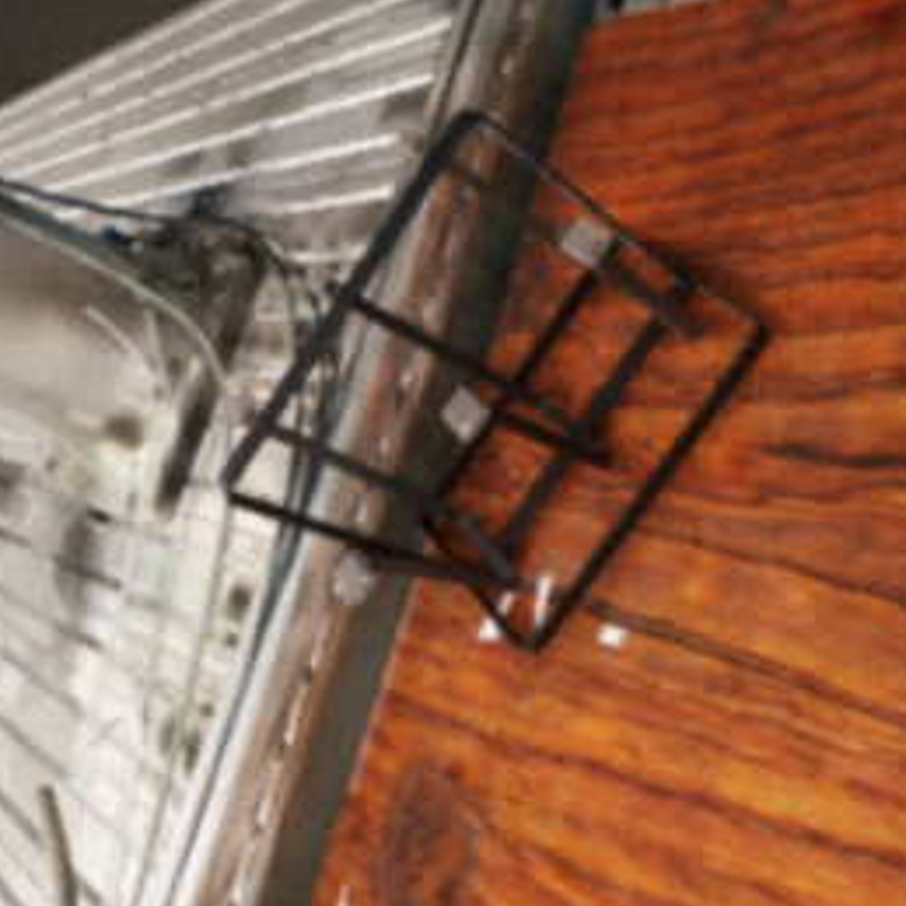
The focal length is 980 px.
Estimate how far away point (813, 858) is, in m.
0.369
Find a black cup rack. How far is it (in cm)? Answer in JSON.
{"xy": [466, 414], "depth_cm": 36.2}
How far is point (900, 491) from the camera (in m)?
0.393
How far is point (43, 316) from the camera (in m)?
0.618
